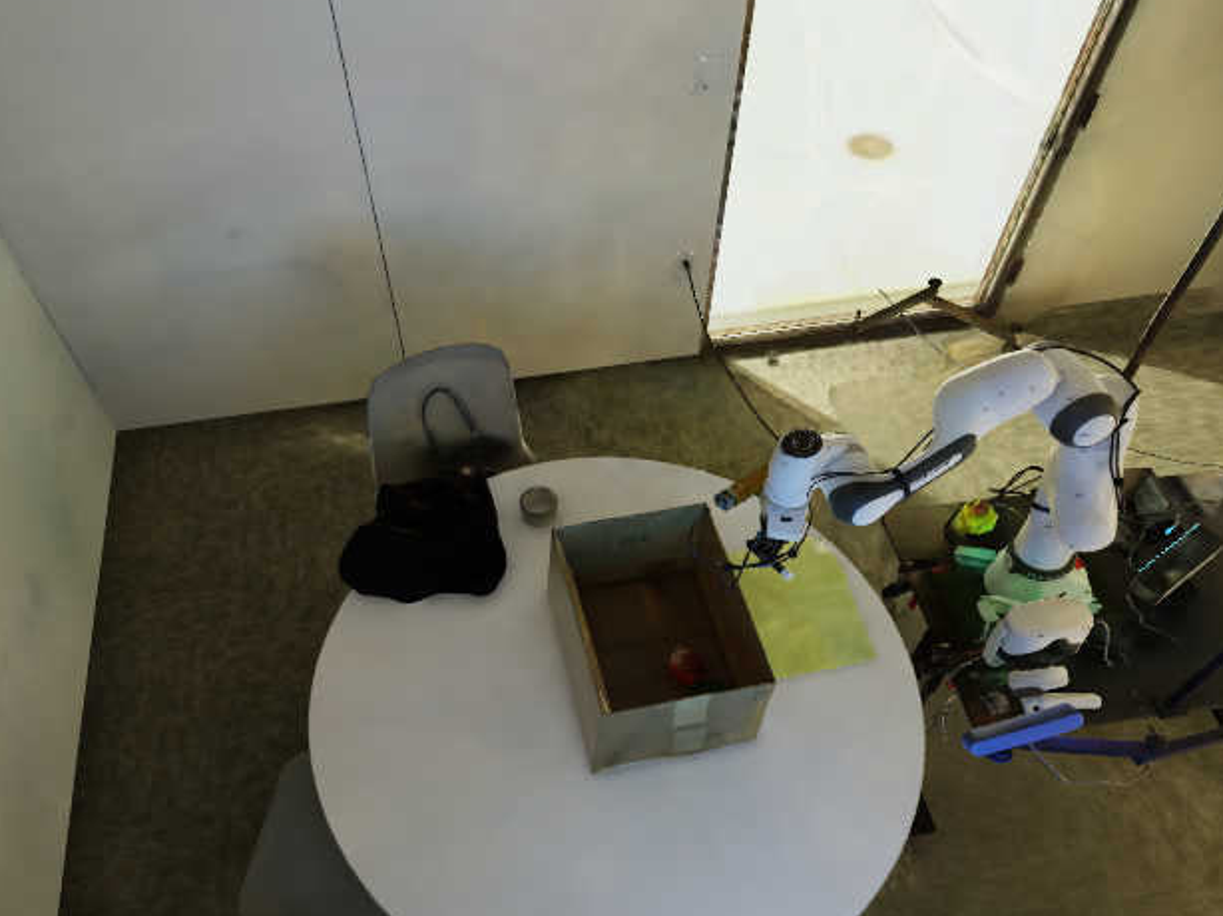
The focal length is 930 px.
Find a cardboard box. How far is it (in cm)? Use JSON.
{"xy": [624, 642], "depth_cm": 217.4}
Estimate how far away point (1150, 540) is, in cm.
216.8
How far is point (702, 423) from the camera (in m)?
3.551
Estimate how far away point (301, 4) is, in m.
2.552
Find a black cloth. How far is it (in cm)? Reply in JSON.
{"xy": [421, 562], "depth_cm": 227.4}
